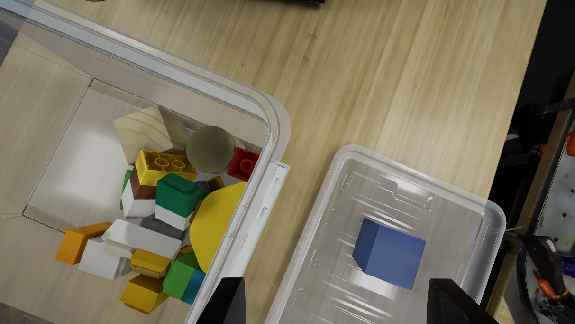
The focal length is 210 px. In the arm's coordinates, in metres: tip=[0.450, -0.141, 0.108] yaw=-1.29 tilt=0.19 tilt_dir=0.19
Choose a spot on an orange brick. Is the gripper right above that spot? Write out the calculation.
Orange brick: at (74, 252)
Spot straight below the gripper: (310, 218)
Offset right in the image: about -0.247 m
Offset up in the image: about -0.030 m
Image right, in the arm's axes = (cos(yaw), sin(yaw)) = (cos(-1.29), sin(-1.29)) = (0.277, -0.961)
Image up, in the arm's axes = (-sin(yaw), cos(yaw)) = (0.961, 0.277)
Move = offset right * image right + offset up * image up = -0.247 * (0.277, -0.961) + (-0.030) * (0.961, 0.277) = (-0.097, 0.229) m
New position = tip + move = (0.450, -0.141) + (-0.097, 0.229) = (0.353, 0.088) m
Distance to move = sqrt((-0.097)^2 + 0.229^2) = 0.249 m
Lined up (within 0.02 m)? 0.249 >= 0.02, so no
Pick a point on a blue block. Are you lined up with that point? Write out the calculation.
Blue block: at (388, 247)
Spot straight below the gripper: (310, 218)
Offset right in the image: about 0.080 m
Offset up in the image: about -0.023 m
Image right, in the arm's axes = (cos(yaw), sin(yaw)) = (cos(-1.29), sin(-1.29)) = (0.277, -0.961)
Image up, in the arm's axes = (-sin(yaw), cos(yaw)) = (0.961, 0.277)
Move = offset right * image right + offset up * image up = 0.080 * (0.277, -0.961) + (-0.023) * (0.961, 0.277) = (0.000, -0.083) m
New position = tip + move = (0.450, -0.141) + (0.000, -0.083) = (0.450, -0.224) m
Distance to move = sqrt(0.000^2 + (-0.083)^2) = 0.083 m
Lined up (within 0.02 m)? 0.083 >= 0.02, so no
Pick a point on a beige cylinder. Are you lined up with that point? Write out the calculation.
Beige cylinder: at (204, 154)
Spot straight below the gripper: (310, 218)
Offset right in the image: about -0.115 m
Offset up in the image: about 0.073 m
Image right, in the arm's axes = (cos(yaw), sin(yaw)) = (cos(-1.29), sin(-1.29)) = (0.277, -0.961)
Image up, in the arm's axes = (-sin(yaw), cos(yaw)) = (0.961, 0.277)
Move = offset right * image right + offset up * image up = -0.115 * (0.277, -0.961) + 0.073 * (0.961, 0.277) = (0.038, 0.131) m
New position = tip + move = (0.450, -0.141) + (0.038, 0.131) = (0.488, -0.010) m
Distance to move = sqrt(0.038^2 + 0.131^2) = 0.136 m
Lined up (within 0.02 m)? 0.136 >= 0.02, so no
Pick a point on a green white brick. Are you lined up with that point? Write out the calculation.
Green white brick: at (174, 212)
Spot straight below the gripper: (310, 218)
Offset right in the image: about -0.132 m
Offset up in the image: about 0.015 m
Image right, in the arm's axes = (cos(yaw), sin(yaw)) = (cos(-1.29), sin(-1.29)) = (0.277, -0.961)
Image up, in the arm's axes = (-sin(yaw), cos(yaw)) = (0.961, 0.277)
Move = offset right * image right + offset up * image up = -0.132 * (0.277, -0.961) + 0.015 * (0.961, 0.277) = (-0.022, 0.131) m
New position = tip + move = (0.450, -0.141) + (-0.022, 0.131) = (0.428, -0.010) m
Distance to move = sqrt((-0.022)^2 + 0.131^2) = 0.133 m
Lined up (within 0.02 m)? 0.133 >= 0.02, so no
